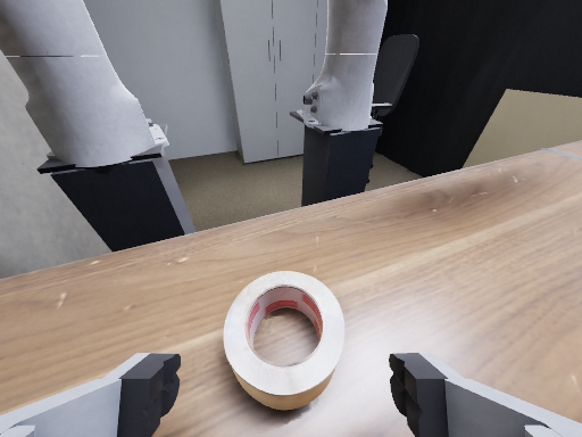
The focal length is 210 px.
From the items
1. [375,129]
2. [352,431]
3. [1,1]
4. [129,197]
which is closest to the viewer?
[352,431]

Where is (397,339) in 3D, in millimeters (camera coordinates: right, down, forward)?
(69, 79, 134)

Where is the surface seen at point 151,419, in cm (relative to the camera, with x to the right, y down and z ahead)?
(-4.2, 6.0, 6.2)

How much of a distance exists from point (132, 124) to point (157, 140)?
0.055 metres

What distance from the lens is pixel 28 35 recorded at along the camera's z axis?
24.5 centimetres

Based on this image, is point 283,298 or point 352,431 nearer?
point 352,431

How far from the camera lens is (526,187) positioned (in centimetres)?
28.3

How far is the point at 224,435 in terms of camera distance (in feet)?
0.329

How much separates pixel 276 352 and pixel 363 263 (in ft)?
0.329

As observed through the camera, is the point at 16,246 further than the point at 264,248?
Yes

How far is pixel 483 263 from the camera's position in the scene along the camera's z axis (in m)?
0.182

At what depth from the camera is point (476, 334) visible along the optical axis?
0.136 metres

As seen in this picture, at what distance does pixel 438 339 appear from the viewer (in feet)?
0.438

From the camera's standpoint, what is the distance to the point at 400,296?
157 mm

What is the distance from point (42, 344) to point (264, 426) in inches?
5.92

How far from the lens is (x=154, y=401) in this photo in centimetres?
6.4

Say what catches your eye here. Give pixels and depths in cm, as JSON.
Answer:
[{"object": "white roll", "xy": [318, 302], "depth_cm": 12.4}]

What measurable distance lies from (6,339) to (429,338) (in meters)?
0.275
